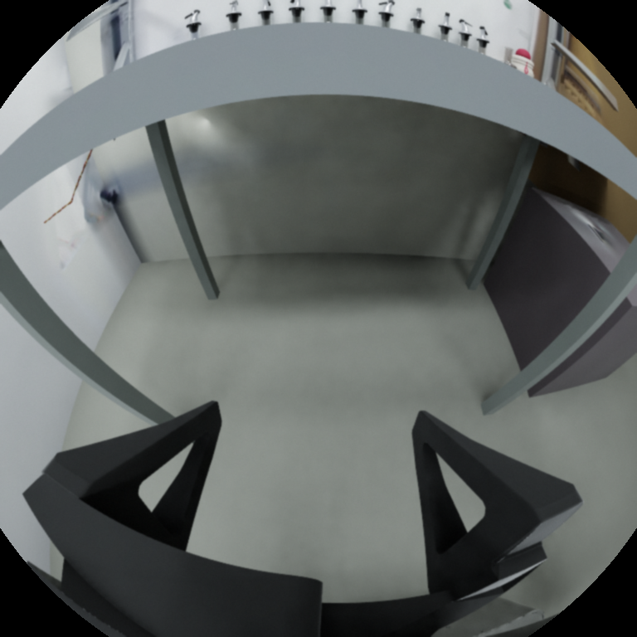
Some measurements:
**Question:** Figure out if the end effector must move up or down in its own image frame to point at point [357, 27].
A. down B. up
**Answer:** B. up

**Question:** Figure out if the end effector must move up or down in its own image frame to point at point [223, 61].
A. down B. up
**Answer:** B. up

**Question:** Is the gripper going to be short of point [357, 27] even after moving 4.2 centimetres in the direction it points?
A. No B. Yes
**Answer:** A. No

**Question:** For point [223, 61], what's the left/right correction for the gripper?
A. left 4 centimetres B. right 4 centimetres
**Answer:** A. left 4 centimetres

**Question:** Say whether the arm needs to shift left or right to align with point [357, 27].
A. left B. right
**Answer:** B. right

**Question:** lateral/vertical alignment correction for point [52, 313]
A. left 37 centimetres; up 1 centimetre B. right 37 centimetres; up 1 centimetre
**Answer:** A. left 37 centimetres; up 1 centimetre

